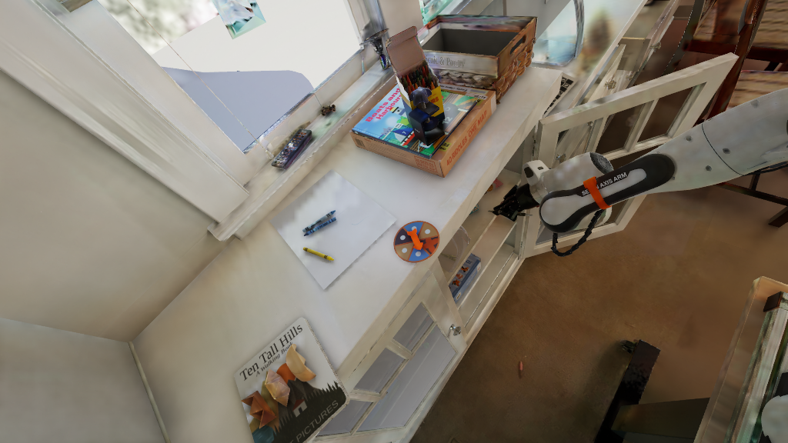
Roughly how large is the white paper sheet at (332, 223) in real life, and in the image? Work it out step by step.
True size ≈ 21.5 cm
Endpoints: (296, 255), (365, 195)
Size in the image = √((365 - 296)² + (255 - 195)²) = 91 px
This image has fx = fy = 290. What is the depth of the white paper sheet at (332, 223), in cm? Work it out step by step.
Distance from the camera = focal length × true size / size in the image = 290 × 21.5 / 91 = 68.5 cm
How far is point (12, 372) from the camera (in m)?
0.440
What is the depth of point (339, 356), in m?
0.518
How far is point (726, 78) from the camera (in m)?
1.083
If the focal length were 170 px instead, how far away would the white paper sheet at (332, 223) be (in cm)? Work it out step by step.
Distance from the camera = focal length × true size / size in the image = 170 × 21.5 / 91 = 40.2 cm
